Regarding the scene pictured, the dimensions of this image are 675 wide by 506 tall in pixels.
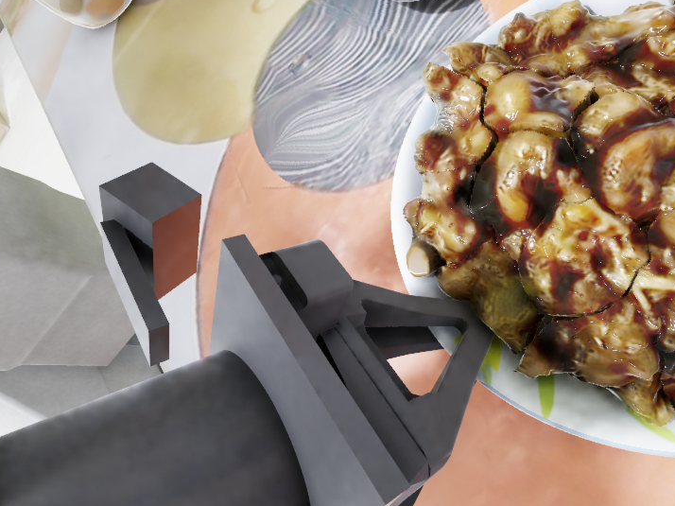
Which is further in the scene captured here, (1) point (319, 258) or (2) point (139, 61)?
(2) point (139, 61)

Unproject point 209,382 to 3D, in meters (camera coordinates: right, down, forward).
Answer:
(-0.030, 0.031, 0.107)

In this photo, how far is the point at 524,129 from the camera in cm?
15.6

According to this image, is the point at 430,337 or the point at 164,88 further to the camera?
the point at 164,88

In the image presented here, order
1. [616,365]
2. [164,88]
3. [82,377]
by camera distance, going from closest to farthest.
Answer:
[616,365], [164,88], [82,377]

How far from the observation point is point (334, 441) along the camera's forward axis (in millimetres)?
83

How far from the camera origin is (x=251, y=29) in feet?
1.155

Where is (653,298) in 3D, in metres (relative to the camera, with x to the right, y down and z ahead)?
(0.097, 0.014, 0.135)

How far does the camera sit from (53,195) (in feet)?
1.869

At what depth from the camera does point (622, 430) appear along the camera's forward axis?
5.43 inches

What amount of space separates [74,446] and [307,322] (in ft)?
0.181

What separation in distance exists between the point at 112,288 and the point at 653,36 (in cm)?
55.3

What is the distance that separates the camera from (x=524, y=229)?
0.158 meters

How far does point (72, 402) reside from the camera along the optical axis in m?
0.579

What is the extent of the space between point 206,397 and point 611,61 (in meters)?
0.185

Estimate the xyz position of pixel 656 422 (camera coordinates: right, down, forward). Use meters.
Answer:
(0.099, 0.053, 0.137)

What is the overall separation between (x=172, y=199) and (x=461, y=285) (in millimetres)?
112

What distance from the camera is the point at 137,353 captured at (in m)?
0.716

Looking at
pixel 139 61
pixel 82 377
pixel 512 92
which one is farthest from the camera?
pixel 82 377

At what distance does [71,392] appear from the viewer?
1.934 ft

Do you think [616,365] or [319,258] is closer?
[319,258]

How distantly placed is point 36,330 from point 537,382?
528mm

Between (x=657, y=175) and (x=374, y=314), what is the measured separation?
0.321ft
